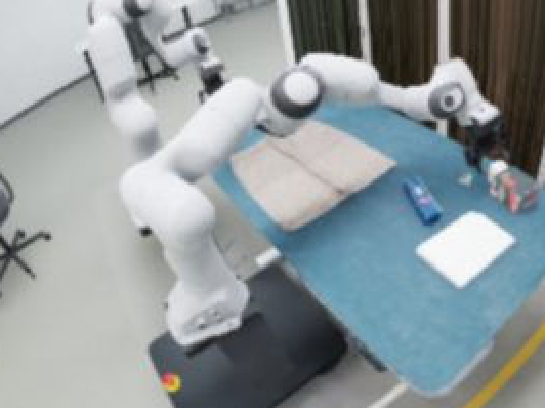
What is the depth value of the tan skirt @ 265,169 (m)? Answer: Approximately 1.34 m
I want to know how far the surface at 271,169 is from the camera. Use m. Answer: Approximately 1.34 m
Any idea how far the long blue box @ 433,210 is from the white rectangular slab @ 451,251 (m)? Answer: Approximately 0.13 m
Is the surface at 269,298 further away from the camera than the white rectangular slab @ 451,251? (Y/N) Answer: Y
